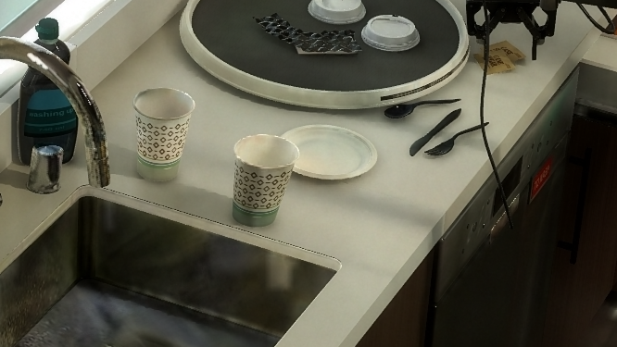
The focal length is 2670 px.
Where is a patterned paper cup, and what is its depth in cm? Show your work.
Position in the image: (157, 150)
Edge pixels: (163, 87), (163, 181)
Size in the image = 181 - 87 = 94 px
True size ≈ 13.4 cm
Depth = focal length · true size / size in the image = 2670 · 13.4 / 94 = 380.6 cm
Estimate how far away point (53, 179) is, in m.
3.78
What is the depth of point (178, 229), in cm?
380.0
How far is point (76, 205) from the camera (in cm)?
382.1
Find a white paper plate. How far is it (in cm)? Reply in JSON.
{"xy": [328, 153], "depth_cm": 393.5}
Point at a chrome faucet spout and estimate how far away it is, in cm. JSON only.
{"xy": [69, 88], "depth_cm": 336.8}
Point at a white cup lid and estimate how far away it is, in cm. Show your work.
Position in the image: (405, 35)
Edge pixels: (361, 33), (418, 33)
Size in the image = 418 - 361 = 57 px
True size ≈ 9.0 cm
Depth = focal length · true size / size in the image = 2670 · 9.0 / 57 = 421.6 cm
